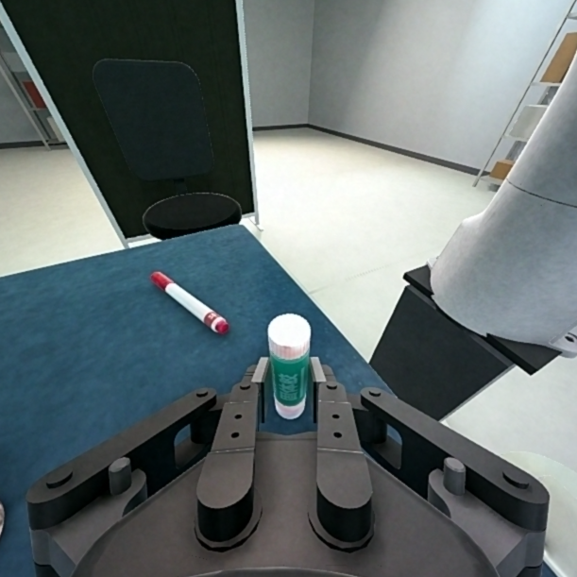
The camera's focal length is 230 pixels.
From where this photo was taken, how far away is the spot at pixel <241, 184>? Answer: 1736 millimetres.
Relative to the camera, is the spot at pixel <289, 321> nearer than the spot at pixel <138, 169>? Reply YES or NO. Answer: YES.
Tell me how far it is between the spot at pixel <138, 169> and the chair @ <156, 93>. Answer: 345 millimetres.
From the camera's viewpoint, is the chair @ <156, 93> closer in than the spot at pixel <226, 142>? Reply YES or NO. Answer: YES.
depth from camera for the spot at pixel <512, 237> Answer: 218 millimetres.
Let me know the depth of the spot at pixel <28, 544>. Answer: 140 millimetres.
